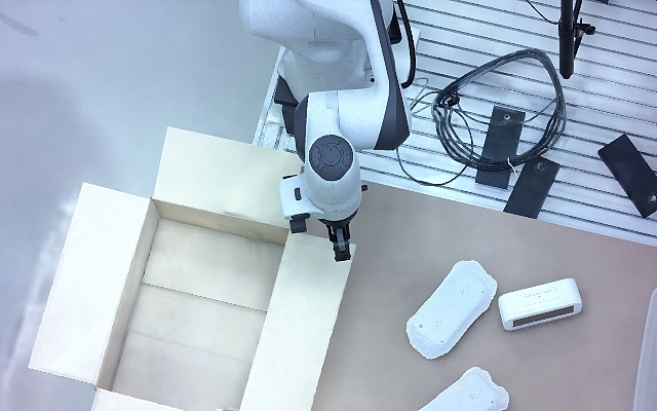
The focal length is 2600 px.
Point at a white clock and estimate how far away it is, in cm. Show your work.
Location: (538, 307)
Endpoints: (501, 314), (579, 294)
Size in the image = √((579 − 501)² + (314 − 294)²) = 81 px
Real size ≈ 14.0 cm
Distance = focal length × real size / size in the image = 2600 × 14.0 / 81 = 449.4 cm
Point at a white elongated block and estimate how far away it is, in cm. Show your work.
Location: (432, 341)
Endpoints: (417, 350), (484, 270)
Size in the image = √((484 − 417)² + (350 − 270)²) = 104 px
Real size ≈ 18.3 cm
Distance = focal length × real size / size in the image = 2600 × 18.3 / 104 = 457.5 cm
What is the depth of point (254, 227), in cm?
454.2
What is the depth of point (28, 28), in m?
5.735
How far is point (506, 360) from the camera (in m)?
4.511
